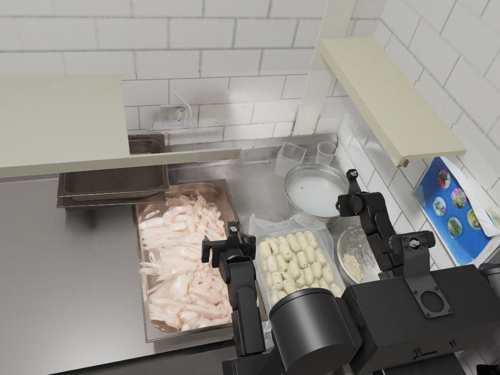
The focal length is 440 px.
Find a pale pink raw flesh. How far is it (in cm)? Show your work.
Location: (181, 281)
Edge pixels: (173, 298), (185, 274)
Apparent size = √((185 - 173)² + (298 - 274)²) = 27 px
Actual size ≈ 7.1 cm
Depth = focal length × actual size / apparent size = 440 × 7.1 / 27 = 115.7 cm
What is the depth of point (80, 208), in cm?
147.5
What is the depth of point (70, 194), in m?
1.302
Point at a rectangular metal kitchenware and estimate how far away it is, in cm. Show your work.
Location: (63, 203)
Edge pixels: (57, 202), (165, 197)
Apparent size = √((165 - 57)² + (202 - 197)²) = 108 px
Actual size ≈ 32.6 cm
Depth = focal length × actual size / apparent size = 440 × 32.6 / 108 = 132.8 cm
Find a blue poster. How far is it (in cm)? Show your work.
Location: (458, 226)
Edge pixels: (427, 168), (481, 253)
Apparent size = √((481 - 427)² + (253 - 168)²) = 101 px
Actual size ≈ 28.3 cm
Depth = focal length × actual size / apparent size = 440 × 28.3 / 101 = 123.3 cm
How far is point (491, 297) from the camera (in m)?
0.769
